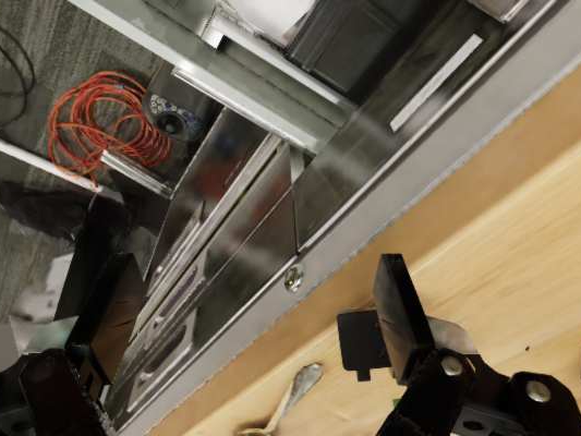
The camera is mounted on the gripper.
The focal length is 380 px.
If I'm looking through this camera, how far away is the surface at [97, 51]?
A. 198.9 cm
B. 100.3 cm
B
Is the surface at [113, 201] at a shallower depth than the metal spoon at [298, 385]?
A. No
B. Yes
A
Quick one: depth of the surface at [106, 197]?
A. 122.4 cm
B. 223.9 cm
A
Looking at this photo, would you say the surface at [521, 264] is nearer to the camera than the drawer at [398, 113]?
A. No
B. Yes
B
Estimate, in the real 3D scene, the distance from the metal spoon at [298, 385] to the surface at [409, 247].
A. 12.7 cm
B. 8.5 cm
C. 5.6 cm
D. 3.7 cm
A
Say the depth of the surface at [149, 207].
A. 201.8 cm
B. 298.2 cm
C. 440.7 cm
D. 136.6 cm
D
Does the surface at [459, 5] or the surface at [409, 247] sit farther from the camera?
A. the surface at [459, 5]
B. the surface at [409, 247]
A
